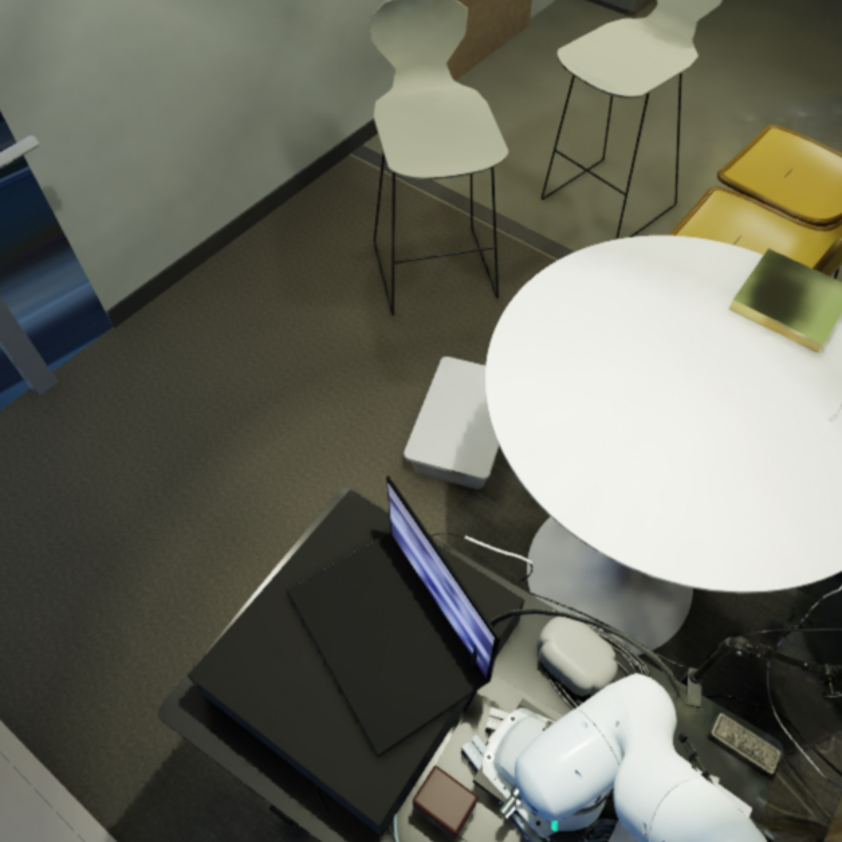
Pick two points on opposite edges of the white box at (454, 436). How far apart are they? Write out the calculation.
Real size ≈ 45.2 cm
Opposite edges: (442, 479), (477, 363)
Size in the image = √((477 − 442)² + (479 − 363)²) = 121 px
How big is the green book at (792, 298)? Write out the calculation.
Real size ≈ 21.7 cm
Opposite edges: (748, 277), (837, 321)
Size in the image = √((837 − 748)² + (321 − 277)²) = 99 px
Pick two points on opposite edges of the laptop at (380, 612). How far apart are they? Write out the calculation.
Real size ≈ 35.5 cm
Opposite edges: (343, 558), (448, 710)
Size in the image = √((448 − 343)² + (710 − 558)²) = 185 px
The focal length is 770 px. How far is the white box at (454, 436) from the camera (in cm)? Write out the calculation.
Depth = focal length × real size ÷ size in the image = 770 × 45.2 ÷ 121 = 287.6 cm
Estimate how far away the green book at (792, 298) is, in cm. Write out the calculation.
Depth = focal length × real size ÷ size in the image = 770 × 21.7 ÷ 99 = 168.8 cm
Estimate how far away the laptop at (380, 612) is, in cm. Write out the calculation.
Depth = focal length × real size ÷ size in the image = 770 × 35.5 ÷ 185 = 147.8 cm
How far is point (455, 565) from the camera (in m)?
1.557
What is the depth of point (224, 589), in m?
2.464
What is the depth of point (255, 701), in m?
1.386
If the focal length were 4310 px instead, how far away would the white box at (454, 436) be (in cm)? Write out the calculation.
Depth = focal length × real size ÷ size in the image = 4310 × 45.2 ÷ 121 = 1610.0 cm
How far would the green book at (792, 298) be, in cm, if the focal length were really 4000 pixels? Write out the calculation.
Depth = focal length × real size ÷ size in the image = 4000 × 21.7 ÷ 99 = 876.8 cm
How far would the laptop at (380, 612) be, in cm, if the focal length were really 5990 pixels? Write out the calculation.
Depth = focal length × real size ÷ size in the image = 5990 × 35.5 ÷ 185 = 1149.4 cm
